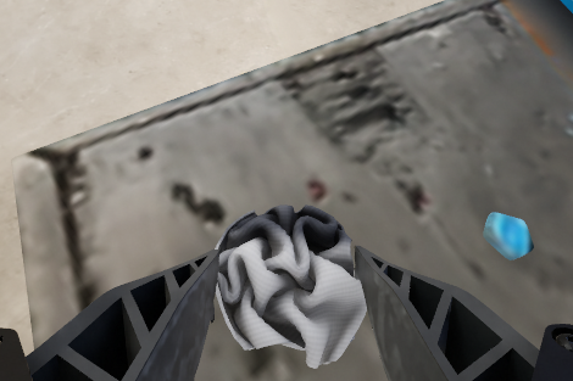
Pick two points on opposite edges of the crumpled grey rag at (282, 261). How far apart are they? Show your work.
Actual size ≈ 4.3 cm
Edge pixels: (270, 208), (302, 350)
Size in pixels = √((302 − 270)² + (350 − 208)²) = 146 px
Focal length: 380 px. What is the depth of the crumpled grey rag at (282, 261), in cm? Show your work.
Depth = focal length × actual size ÷ size in pixels = 380 × 4.3 ÷ 146 = 11.2 cm
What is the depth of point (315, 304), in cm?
10.7
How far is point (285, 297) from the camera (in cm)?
10.8
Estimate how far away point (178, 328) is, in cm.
7.4
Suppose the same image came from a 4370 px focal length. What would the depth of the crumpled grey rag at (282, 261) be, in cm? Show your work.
Depth = focal length × actual size ÷ size in pixels = 4370 × 4.3 ÷ 146 = 128.7 cm
